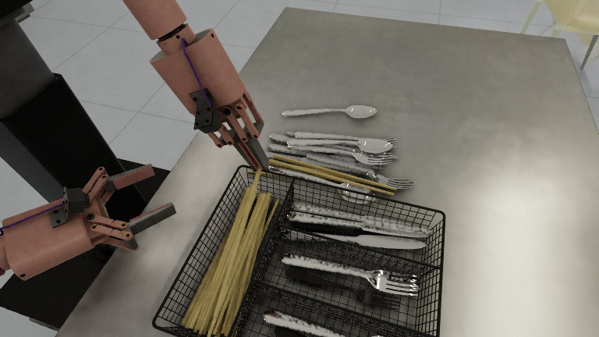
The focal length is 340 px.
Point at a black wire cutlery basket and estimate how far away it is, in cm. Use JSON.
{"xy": [303, 297], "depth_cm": 41.5}
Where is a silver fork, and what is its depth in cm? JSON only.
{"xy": [381, 179], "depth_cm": 57.8}
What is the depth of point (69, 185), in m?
0.719
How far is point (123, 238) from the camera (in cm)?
42.6
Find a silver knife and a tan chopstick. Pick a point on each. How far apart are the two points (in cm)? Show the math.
Silver knife: pixel (292, 218), depth ~ 53.2 cm
Tan chopstick: pixel (255, 182), depth ~ 49.0 cm
Gap in the image plane ~ 7.8 cm
Depth gap = 53.2 - 49.0 = 4.2 cm
Total distance = sqrt(gap in the image plane**2 + depth gap**2) = sqrt(7.8**2 + 4.2**2) = 8.9 cm
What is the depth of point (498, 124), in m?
0.672
